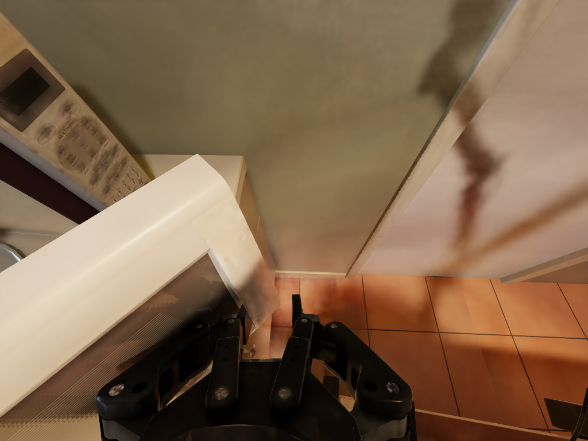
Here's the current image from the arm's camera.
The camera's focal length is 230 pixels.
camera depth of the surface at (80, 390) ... 10.6 centimetres
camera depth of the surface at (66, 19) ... 31.3 centimetres
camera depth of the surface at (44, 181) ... 27.1 centimetres
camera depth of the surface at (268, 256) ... 95.2 centimetres
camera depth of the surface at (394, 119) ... 42.4 centimetres
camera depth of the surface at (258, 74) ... 36.5 centimetres
